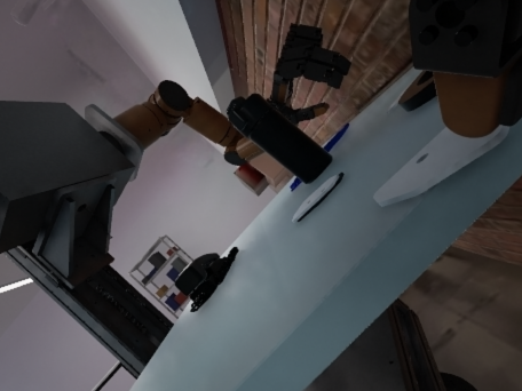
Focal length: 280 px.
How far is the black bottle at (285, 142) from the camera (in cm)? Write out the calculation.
Physical size ≈ 14.5 cm
Edge pixels: (259, 121), (321, 172)
Apparent size = √((321 − 259)² + (172 − 121)²) = 80 px
Distance = focal length × physical size ÷ apparent size = 280 × 14.5 ÷ 80 = 50.8 cm
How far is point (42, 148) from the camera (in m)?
0.598
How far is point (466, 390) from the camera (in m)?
0.650
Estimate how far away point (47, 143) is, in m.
0.616
